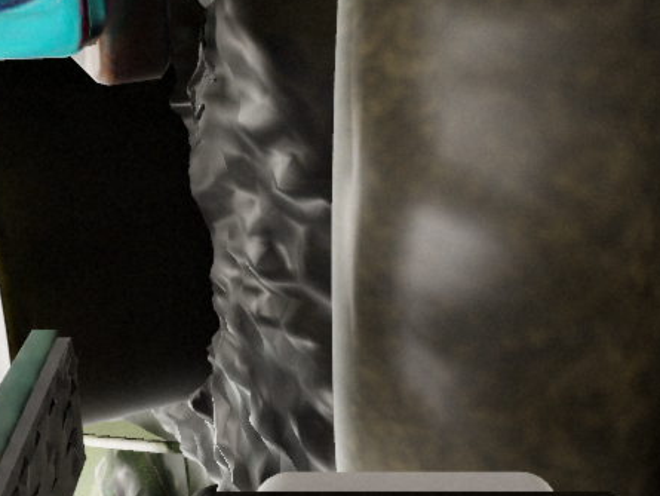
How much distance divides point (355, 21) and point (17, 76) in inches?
16.41

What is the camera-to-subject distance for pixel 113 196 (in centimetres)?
56.7

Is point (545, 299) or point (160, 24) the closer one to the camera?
point (545, 299)

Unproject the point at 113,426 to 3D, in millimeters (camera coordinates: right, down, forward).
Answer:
(-149, 123, 908)

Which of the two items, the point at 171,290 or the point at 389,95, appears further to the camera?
the point at 171,290

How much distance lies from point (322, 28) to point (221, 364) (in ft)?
0.634

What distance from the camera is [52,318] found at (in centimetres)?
56.3

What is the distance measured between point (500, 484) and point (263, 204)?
412mm

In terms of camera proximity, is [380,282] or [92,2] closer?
[380,282]

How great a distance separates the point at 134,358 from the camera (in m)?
0.593

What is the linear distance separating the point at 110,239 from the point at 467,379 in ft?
1.340

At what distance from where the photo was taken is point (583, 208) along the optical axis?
0.541ft

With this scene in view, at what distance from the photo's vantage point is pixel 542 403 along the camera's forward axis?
0.561 ft

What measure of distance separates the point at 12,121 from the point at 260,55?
14.2 cm

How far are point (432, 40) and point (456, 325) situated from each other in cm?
3.8

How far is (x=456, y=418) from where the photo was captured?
0.576 ft

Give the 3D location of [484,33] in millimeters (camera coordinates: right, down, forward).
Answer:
(20, -28, 170)

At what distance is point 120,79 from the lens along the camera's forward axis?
0.490 meters

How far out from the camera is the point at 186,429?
67.9 centimetres

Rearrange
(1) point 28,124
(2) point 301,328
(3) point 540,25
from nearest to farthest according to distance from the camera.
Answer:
(3) point 540,25
(2) point 301,328
(1) point 28,124

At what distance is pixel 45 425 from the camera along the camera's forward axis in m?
0.181

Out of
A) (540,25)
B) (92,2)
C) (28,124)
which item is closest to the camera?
(540,25)

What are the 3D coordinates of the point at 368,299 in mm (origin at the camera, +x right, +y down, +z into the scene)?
(5, 7, 182)
